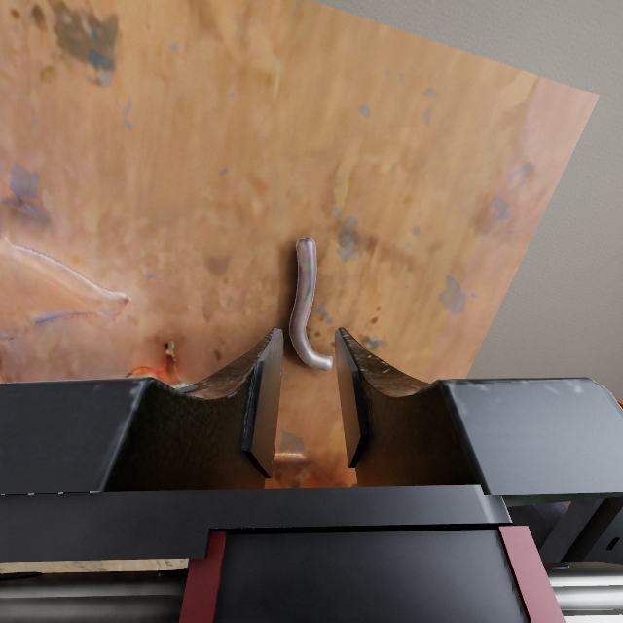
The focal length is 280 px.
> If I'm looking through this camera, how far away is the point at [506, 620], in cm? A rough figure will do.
2 cm
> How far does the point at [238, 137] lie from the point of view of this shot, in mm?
137 mm
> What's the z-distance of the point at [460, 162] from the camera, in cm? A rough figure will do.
14 cm
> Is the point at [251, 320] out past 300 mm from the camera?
no
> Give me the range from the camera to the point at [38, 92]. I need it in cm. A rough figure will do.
13 cm
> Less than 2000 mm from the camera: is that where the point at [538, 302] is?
yes
